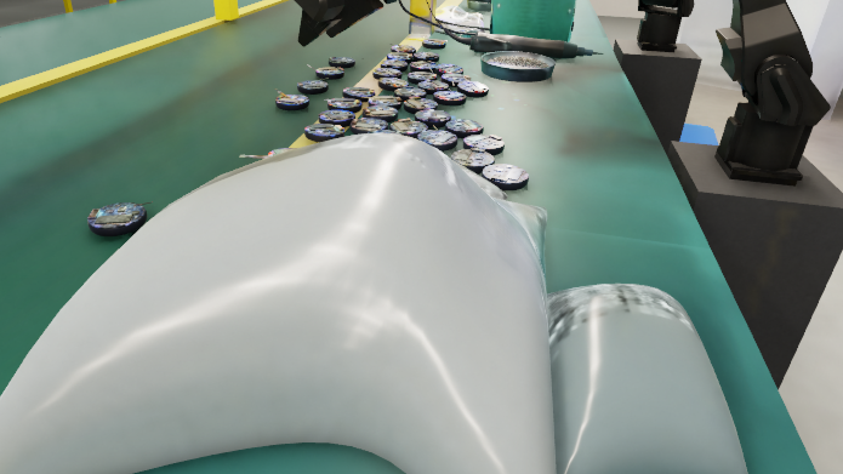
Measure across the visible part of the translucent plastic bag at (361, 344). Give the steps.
Physical size ≈ 23.9 cm
Edge pixels: (51, 321), (550, 358)
Size in the image = √((550 - 51)² + (358 - 321)²) = 500 px
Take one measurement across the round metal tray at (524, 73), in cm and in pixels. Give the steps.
Physical size ≈ 11.5 cm
Edge pixels: (480, 63), (553, 70)
Size in the image = √((553 - 480)² + (70 - 63)²) = 73 px
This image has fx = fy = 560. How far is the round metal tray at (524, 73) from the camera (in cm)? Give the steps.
Distance from the camera = focal length · physical size / size in the image = 560 · 11.5 / 73 = 88.2 cm
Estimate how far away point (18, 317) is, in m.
0.37
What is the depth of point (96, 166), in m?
0.58
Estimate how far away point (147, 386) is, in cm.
25.6
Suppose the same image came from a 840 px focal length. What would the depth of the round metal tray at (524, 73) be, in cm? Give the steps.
Distance from the camera = focal length · physical size / size in the image = 840 · 11.5 / 73 = 132.3 cm
